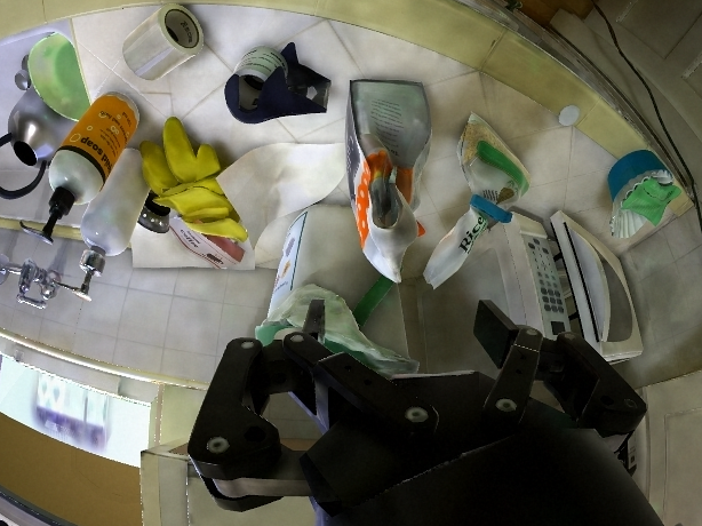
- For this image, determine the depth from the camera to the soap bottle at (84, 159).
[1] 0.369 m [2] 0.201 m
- [2]
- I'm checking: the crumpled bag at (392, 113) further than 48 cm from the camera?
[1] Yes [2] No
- [2]
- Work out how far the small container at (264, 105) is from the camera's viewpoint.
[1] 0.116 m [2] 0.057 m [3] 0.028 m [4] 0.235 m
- [4]
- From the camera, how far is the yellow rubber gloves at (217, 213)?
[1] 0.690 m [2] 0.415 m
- [2]
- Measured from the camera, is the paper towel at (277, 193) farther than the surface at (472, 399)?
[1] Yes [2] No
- [1]
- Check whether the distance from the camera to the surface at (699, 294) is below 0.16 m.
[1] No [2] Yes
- [1]
